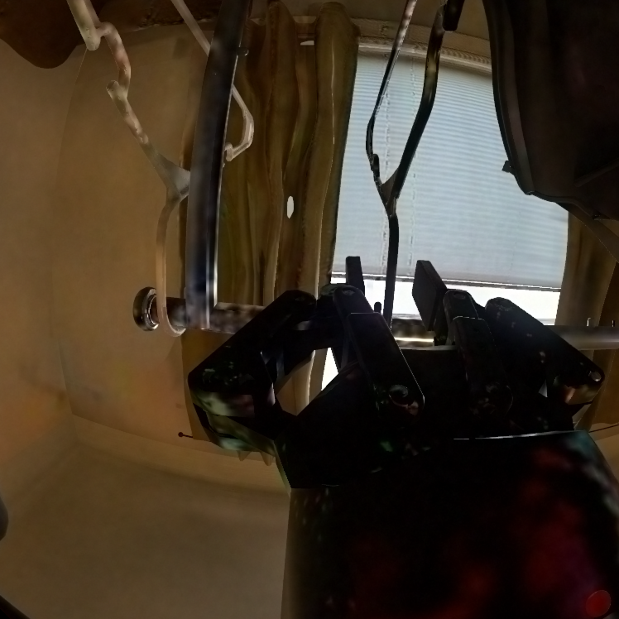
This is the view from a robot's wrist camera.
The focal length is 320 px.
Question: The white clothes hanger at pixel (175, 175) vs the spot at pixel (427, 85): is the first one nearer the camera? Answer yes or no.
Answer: no

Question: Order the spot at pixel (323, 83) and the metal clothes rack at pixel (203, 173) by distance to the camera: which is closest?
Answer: The metal clothes rack at pixel (203, 173), I think.

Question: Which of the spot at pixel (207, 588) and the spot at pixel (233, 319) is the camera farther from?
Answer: Looks like the spot at pixel (207, 588).

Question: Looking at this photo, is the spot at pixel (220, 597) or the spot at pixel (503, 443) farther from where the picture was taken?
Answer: The spot at pixel (220, 597) is deeper.

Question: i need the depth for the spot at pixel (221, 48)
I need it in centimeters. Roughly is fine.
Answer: I'd estimate 17 cm.

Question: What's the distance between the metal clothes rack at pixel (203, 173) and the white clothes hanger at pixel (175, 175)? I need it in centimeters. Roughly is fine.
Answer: Close to 2 cm.

